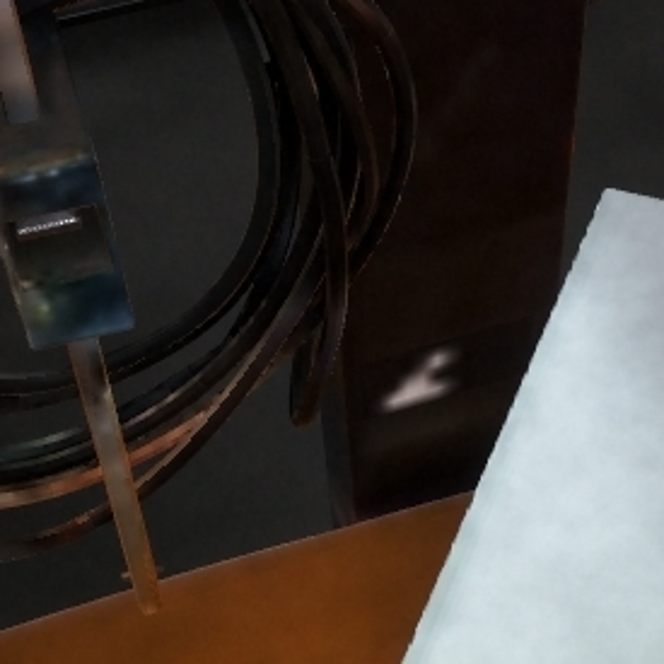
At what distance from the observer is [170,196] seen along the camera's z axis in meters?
1.25

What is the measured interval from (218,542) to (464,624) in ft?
2.75

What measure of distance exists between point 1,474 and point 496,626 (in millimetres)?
218

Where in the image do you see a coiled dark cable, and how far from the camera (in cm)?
[404,85], 34.6 cm

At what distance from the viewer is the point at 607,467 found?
0.672ft

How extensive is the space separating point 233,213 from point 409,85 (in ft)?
2.93

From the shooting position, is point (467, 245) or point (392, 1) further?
point (467, 245)

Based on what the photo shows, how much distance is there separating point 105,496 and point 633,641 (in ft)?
2.93

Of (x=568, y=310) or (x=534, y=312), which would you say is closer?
(x=568, y=310)

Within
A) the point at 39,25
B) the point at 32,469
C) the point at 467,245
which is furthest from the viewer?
the point at 467,245

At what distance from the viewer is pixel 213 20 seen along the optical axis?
55.14 inches

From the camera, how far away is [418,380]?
51.9 centimetres

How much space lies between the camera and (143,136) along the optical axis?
130.2 cm

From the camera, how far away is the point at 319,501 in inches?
41.02

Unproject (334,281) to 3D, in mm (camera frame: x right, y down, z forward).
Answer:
(1, -13, 372)

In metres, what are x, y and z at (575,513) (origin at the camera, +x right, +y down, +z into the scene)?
(0.034, 0.025, 0.202)

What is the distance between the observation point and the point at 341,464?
574 millimetres

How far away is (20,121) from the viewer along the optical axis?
264mm
